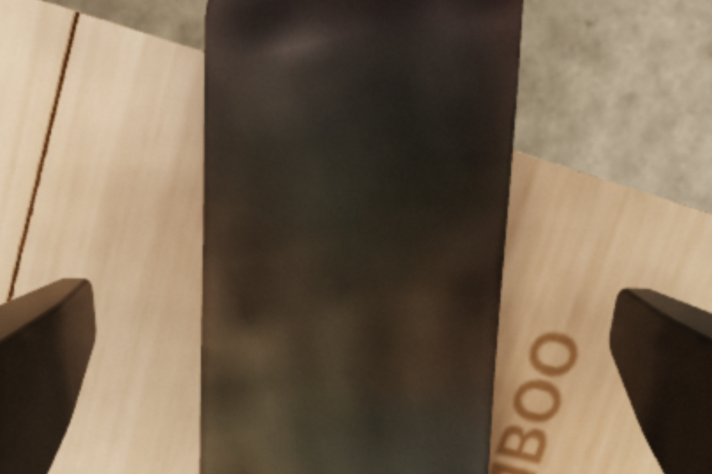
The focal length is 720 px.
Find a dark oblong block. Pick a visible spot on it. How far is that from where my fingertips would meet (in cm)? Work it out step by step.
Where the fingertips would meet: at (353, 316), depth: about 11.0 cm
Dark oblong block: at (395, 272), depth: about 11.5 cm
Forward = object depth - fingertip depth = 11.5 - 11.0 = 0.5 cm
Right of the fingertips: about 0.7 cm
Down from the fingertips: about -0.6 cm
Total distance = sqrt(forward^2 + right^2 + down^2) = sqrt(0.5^2 + 0.7^2 + (-0.6)^2) = 1.0 cm
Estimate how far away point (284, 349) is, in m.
0.117
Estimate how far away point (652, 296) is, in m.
0.102
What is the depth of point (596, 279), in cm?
14.1
